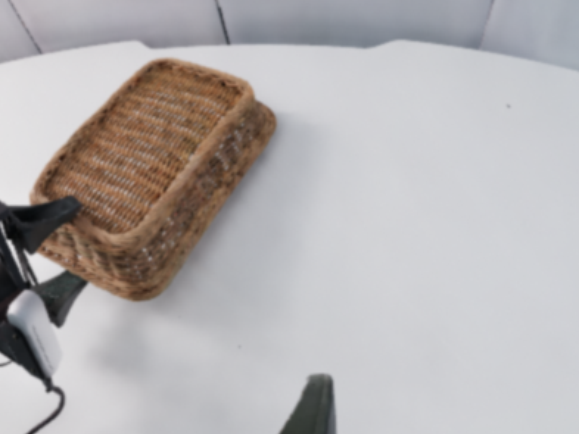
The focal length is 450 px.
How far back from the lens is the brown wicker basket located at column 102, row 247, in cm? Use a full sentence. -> The brown wicker basket located at column 102, row 247 is at a depth of 39.4 centimeters.
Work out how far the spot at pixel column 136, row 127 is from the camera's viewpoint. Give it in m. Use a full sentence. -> The distance between the lens and the spot at pixel column 136, row 127 is 0.477 meters.
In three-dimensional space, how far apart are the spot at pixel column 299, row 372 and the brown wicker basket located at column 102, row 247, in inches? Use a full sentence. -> The spot at pixel column 299, row 372 and the brown wicker basket located at column 102, row 247 sit about 8.6 inches from each other.
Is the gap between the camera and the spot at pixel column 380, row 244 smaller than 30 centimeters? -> No.
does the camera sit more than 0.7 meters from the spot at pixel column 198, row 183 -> No.
